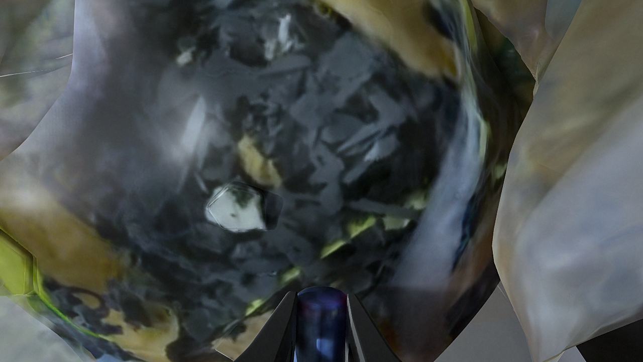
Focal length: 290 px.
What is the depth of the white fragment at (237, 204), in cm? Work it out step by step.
True size ~ 1.9 cm
Opposite edges: (207, 206), (265, 204)
Apparent size = sqrt((265 - 207)**2 + (206 - 204)**2) = 58 px
Distance = focal length * true size / apparent size = 290 * 1.9 / 58 = 9.5 cm
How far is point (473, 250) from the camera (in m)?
0.14
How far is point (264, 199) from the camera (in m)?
0.10
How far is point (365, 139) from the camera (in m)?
0.10
